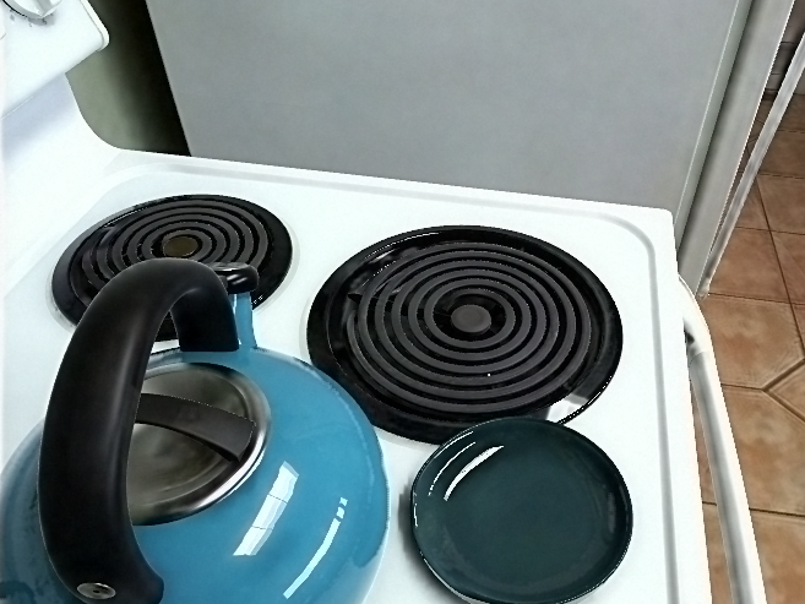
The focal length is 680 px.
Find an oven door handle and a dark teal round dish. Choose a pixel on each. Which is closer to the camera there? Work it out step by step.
Oven door handle: pixel (697, 355), depth ≈ 60.5 cm
Dark teal round dish: pixel (491, 527), depth ≈ 40.7 cm
Comparison: 40.7 < 60.5
Closer: dark teal round dish
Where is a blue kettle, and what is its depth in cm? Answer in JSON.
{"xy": [310, 555], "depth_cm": 30.6}
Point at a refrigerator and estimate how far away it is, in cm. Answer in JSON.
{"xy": [713, 183], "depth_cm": 86.2}
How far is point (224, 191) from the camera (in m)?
0.66
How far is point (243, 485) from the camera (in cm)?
30.4
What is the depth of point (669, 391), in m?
0.49
